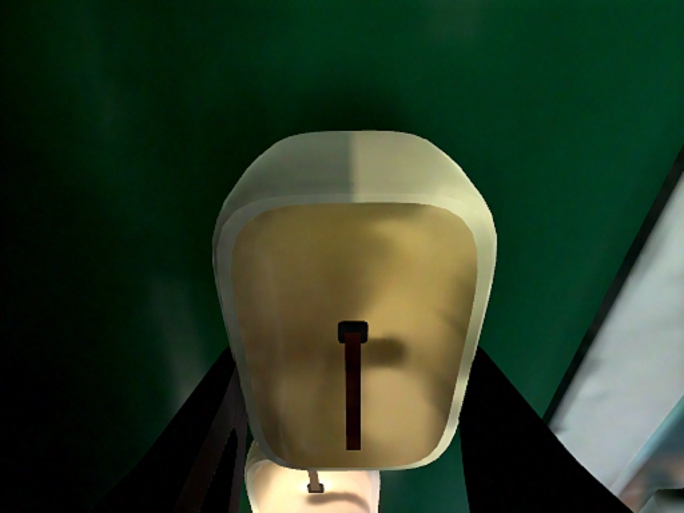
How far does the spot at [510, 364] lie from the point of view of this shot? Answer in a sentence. The spot at [510, 364] sits about 16.8 centimeters away.
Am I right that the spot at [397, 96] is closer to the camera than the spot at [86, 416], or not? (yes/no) yes
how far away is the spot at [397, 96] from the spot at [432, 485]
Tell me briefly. About 17.1 centimeters.
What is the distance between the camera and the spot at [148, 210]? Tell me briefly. 13.0 centimeters from the camera.
